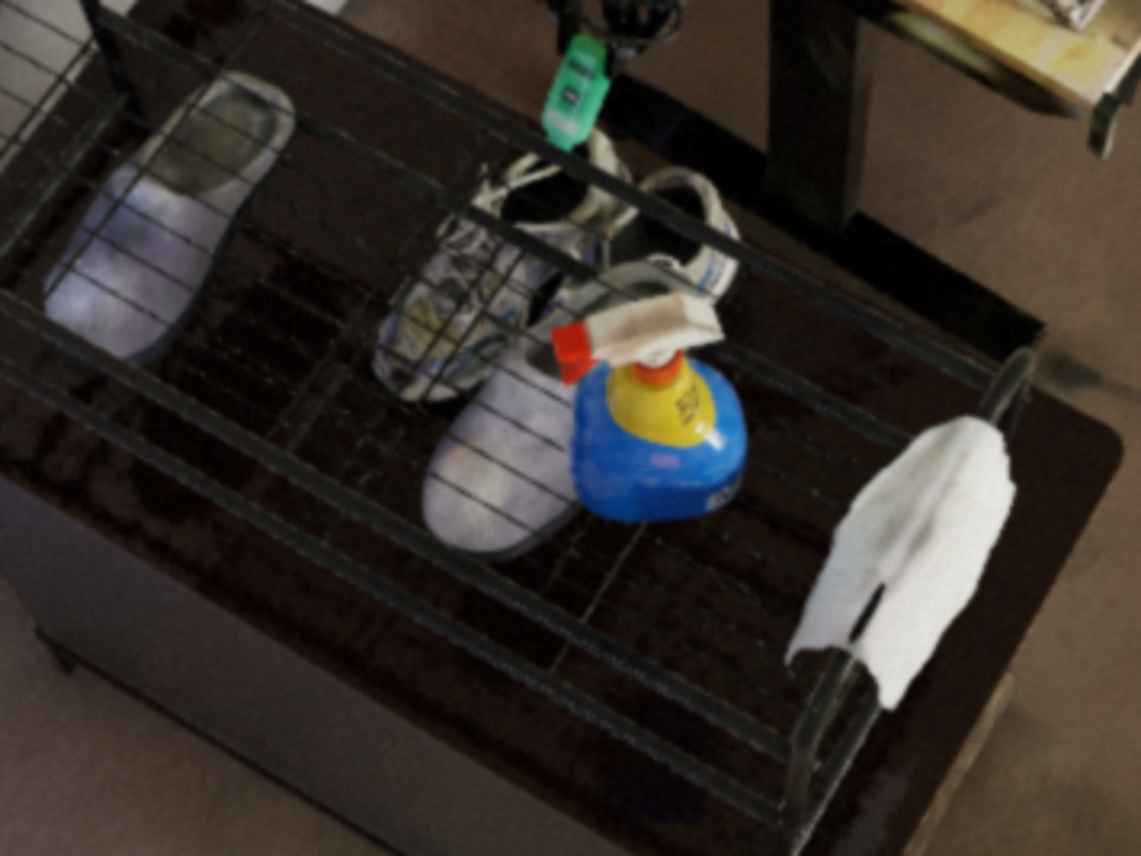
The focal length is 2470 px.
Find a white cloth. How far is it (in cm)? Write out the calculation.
Pixel: (959, 469)
Endpoints: (842, 522), (977, 583)
Span in the image = sqrt((977 - 842)^2 + (583 - 522)^2) = 148 px
Actual span: about 9.2 cm
Depth = focal length * actual span / span in the image = 2470 * 9.2 / 148 = 153.5 cm
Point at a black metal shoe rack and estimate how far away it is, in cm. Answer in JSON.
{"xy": [998, 405], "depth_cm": 151.3}
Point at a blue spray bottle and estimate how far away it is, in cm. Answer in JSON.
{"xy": [697, 411], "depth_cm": 144.9}
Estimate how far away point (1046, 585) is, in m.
1.899
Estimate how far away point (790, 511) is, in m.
1.928
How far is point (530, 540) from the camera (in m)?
1.749
